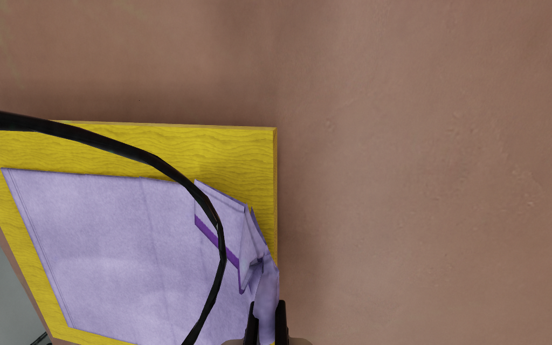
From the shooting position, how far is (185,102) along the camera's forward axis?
0.313 m

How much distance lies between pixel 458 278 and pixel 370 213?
15.0 centimetres

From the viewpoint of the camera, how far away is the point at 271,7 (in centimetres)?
25.4

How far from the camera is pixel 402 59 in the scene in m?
0.245

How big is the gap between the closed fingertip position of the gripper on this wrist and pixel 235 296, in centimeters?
12.5

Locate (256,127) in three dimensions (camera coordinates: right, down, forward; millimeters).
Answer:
(-20, -47, 243)

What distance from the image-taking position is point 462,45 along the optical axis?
23.1 centimetres

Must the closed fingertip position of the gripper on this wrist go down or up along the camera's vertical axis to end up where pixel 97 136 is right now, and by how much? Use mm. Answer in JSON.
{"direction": "up", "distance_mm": 100}

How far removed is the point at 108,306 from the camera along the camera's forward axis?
37.5 cm

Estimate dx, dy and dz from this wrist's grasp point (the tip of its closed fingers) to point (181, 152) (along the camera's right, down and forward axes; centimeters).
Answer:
(-9.8, -11.1, 10.7)

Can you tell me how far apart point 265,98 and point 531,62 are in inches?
10.48

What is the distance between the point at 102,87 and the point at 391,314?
1.778 ft

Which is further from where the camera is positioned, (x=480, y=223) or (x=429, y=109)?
(x=480, y=223)

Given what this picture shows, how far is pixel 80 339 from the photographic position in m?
0.439

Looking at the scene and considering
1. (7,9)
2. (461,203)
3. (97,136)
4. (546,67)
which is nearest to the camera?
(97,136)

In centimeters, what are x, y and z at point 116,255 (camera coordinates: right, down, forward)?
(-22.3, 11.6, 32.8)

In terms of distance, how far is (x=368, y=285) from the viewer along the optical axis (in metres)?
0.350

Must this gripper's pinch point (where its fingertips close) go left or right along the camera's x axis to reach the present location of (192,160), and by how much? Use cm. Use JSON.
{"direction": "left", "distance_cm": 8.6}

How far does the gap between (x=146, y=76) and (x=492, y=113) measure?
41.0cm

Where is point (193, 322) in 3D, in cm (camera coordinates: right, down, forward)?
(-11.7, 21.4, 33.4)

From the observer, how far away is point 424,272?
0.323 metres

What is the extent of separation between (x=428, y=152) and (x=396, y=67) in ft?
0.339

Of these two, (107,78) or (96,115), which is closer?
(107,78)

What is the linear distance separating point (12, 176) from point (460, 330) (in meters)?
0.668

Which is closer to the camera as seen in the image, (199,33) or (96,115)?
(199,33)

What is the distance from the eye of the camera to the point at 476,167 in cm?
26.5

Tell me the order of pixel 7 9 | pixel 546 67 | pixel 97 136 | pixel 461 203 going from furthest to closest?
pixel 7 9
pixel 461 203
pixel 546 67
pixel 97 136
